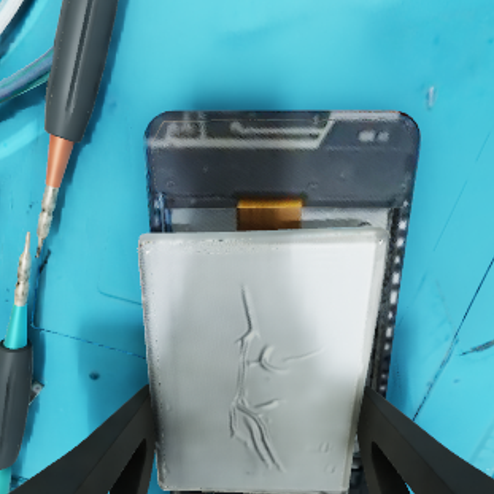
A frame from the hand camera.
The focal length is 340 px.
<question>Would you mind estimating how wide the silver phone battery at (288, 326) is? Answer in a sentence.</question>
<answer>My estimate is 59 mm.</answer>
